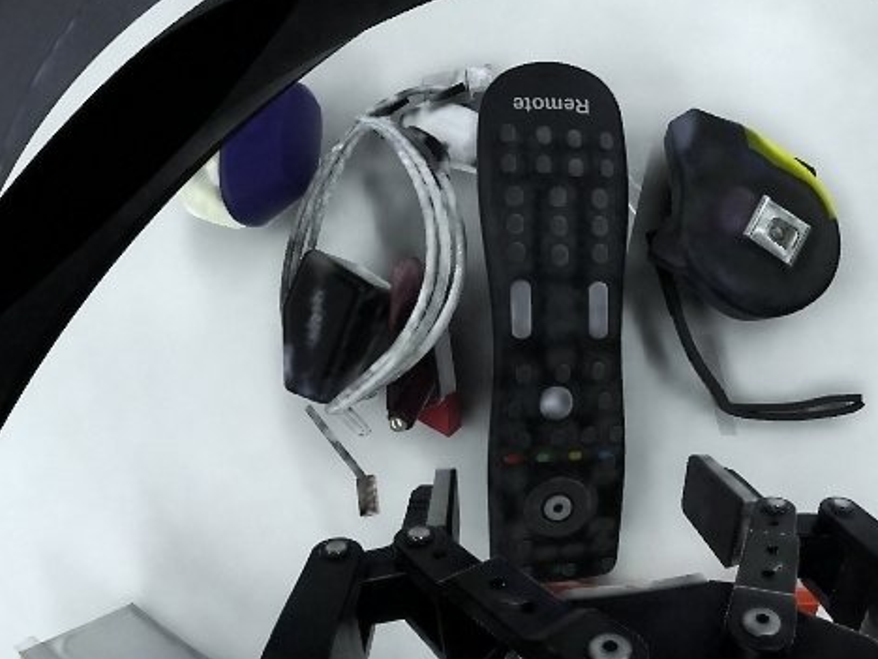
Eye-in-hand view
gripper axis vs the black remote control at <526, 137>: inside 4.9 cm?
no

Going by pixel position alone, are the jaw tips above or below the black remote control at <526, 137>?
In the shot, the jaw tips are below the black remote control at <526, 137>.

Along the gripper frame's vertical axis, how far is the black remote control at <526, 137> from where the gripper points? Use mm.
For the arm to point straight at the black remote control at <526, 137>, its up/down shift in the tool frame is 111 mm up.

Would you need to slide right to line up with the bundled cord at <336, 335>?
no

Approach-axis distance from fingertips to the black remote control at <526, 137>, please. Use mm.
Approx. 9 mm.

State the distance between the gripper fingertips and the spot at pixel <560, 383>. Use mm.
The fingertips are 32 mm from the spot at pixel <560, 383>.

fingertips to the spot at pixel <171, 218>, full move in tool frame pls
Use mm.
Measured from the fingertips in the tool frame, the spot at pixel <171, 218> lies 210 mm left, 101 mm up and 109 mm forward.

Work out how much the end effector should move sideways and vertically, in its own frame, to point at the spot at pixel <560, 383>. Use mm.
To line the gripper up with the spot at pixel <560, 383> in its own frame, it should move 3 mm left and 30 mm up.

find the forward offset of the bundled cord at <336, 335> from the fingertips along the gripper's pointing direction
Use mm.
Around 20 mm to go.

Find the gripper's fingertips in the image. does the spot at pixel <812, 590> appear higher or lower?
In the image, the spot at pixel <812, 590> appears lower than the gripper's fingertips.

